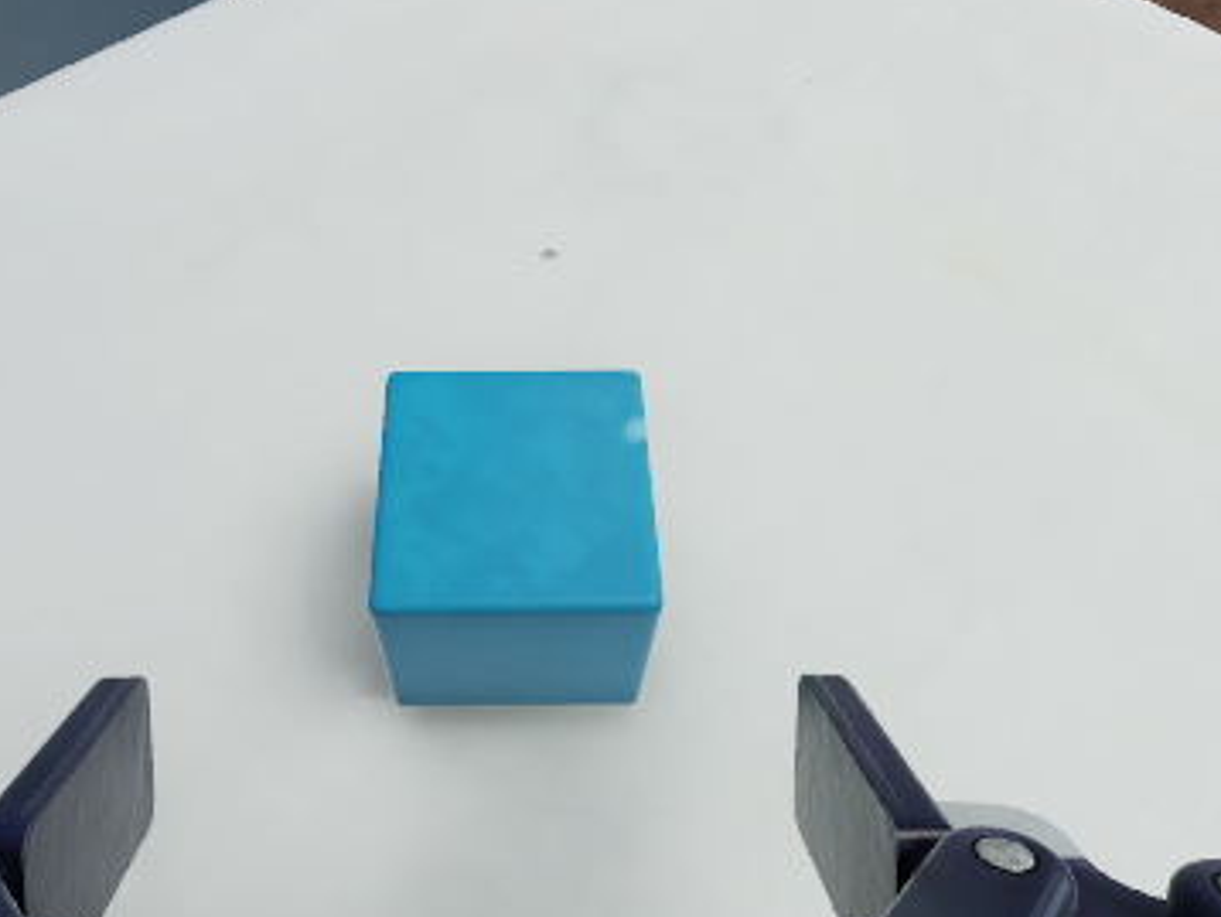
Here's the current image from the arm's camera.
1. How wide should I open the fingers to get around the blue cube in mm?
49
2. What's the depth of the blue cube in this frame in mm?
188
